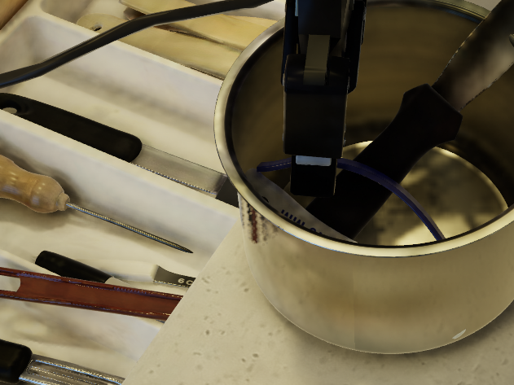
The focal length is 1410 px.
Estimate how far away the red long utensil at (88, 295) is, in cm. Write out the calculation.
Real span ≈ 1.8 cm
Endpoints: (87, 310), (91, 281)
Span in pixels = √((91 - 87)² + (310 - 281)²) = 29 px
Distance = focal length · real span / span in pixels = 1410 · 1.8 / 29 = 87.5 cm
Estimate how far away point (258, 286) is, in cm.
74.8
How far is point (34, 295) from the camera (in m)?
0.881
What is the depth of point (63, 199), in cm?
96.9
